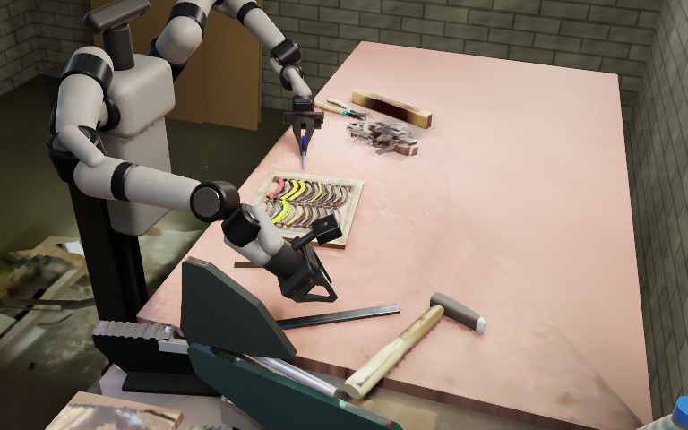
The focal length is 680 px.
The spot at pixel (666,206) appears at a camera distance of 2.4 m.
The dark green machine located at (233,335) is at a depth of 0.8 m.
Comparing the pliers located at (345,107) with the flat steel bar located at (359,314), the nearer to the camera is the flat steel bar.
In the real scene, the dark green machine located at (233,335) and the pliers located at (345,107) are separated by 1.2 m, point to point.
The picture puts the large hammer located at (355,388) at a depth of 1.0 m.
The z-distance from the camera to the long wooden block located at (403,115) is 1.9 m.
